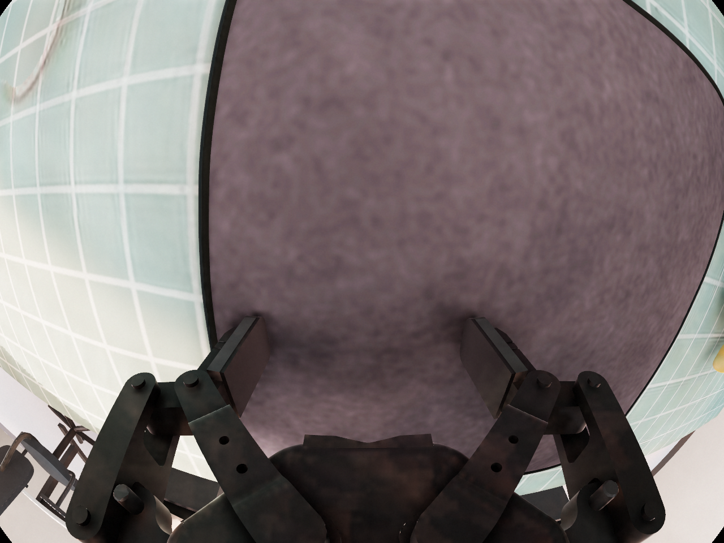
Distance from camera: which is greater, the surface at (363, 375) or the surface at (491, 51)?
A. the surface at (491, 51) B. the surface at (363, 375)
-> B.
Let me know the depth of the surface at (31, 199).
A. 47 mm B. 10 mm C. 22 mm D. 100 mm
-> D.
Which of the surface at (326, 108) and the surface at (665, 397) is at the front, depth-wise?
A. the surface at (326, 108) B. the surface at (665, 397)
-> A.
